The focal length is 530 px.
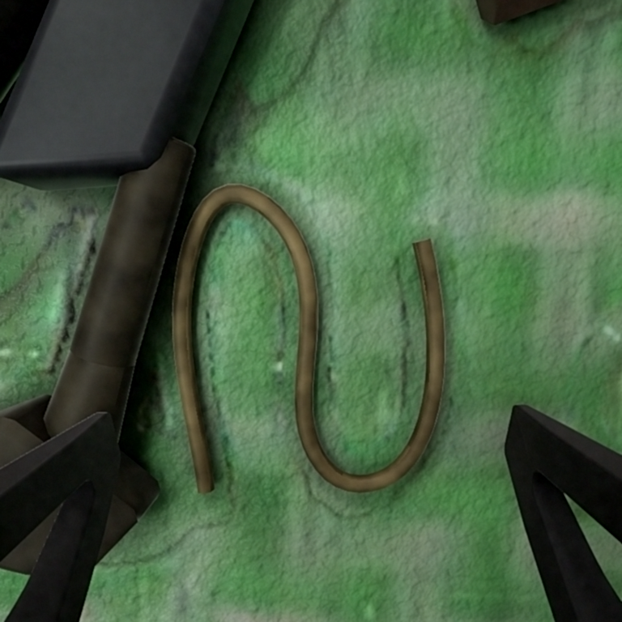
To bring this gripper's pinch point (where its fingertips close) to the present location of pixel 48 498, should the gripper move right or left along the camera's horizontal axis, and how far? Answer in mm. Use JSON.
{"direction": "left", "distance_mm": 45}

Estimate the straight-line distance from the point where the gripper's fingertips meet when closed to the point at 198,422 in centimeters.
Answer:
4.5

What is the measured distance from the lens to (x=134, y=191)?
0.13 metres

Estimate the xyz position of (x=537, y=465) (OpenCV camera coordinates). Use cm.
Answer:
(4.5, 3.1, 10.4)

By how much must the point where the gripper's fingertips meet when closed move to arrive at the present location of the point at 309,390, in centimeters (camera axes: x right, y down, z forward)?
(-0.1, -0.4, 2.9)

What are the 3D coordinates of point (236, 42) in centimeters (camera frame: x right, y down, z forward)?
(-2.0, -7.0, 13.8)

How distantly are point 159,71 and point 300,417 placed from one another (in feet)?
0.31

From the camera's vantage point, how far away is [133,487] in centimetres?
14.2

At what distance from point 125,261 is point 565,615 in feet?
0.39

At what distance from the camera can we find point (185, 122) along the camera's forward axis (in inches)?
5.12

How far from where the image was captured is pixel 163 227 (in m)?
0.13

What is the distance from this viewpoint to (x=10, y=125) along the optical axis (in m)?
0.12

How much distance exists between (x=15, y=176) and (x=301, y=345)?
0.270 ft

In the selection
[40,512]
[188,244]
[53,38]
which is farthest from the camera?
[188,244]

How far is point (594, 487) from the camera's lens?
85 mm

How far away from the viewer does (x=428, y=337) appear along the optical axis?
14.8 centimetres

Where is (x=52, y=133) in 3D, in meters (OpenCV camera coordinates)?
(-0.060, -0.041, 0.121)

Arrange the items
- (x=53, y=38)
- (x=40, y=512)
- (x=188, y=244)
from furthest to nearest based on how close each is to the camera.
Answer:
(x=188, y=244), (x=53, y=38), (x=40, y=512)

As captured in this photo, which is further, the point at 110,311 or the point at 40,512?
the point at 110,311

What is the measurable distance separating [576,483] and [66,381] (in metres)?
0.12

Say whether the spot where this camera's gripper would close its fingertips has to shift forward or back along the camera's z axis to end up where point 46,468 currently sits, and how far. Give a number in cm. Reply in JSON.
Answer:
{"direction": "back", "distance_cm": 3.1}

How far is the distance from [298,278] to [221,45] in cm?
6.1

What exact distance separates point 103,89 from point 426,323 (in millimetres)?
101

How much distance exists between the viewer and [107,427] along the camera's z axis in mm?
114

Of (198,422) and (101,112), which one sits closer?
(101,112)

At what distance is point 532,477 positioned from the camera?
107 millimetres

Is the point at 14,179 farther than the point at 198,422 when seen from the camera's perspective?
No
